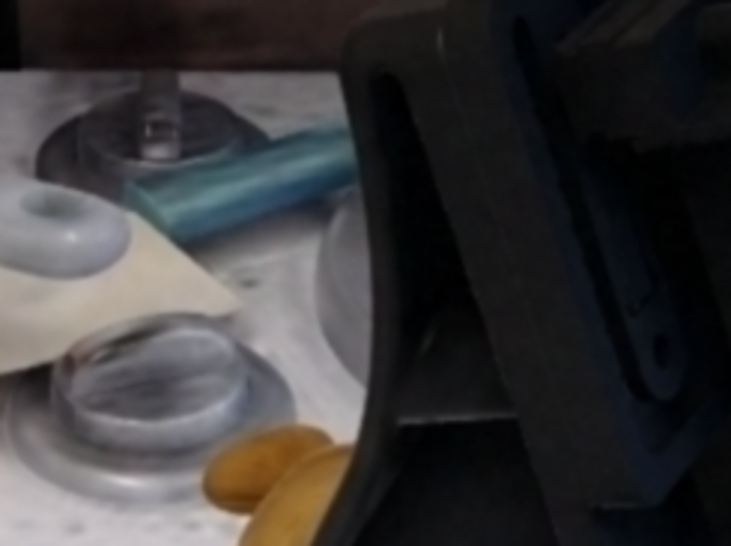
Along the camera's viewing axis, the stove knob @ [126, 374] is 43.8 cm out.
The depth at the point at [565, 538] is 22.2 cm.
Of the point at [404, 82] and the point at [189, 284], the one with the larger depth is the point at [189, 284].
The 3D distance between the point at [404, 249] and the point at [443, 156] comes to 1.4 cm.
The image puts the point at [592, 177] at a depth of 21.4 cm.
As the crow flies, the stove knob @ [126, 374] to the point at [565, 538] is 22.4 cm.
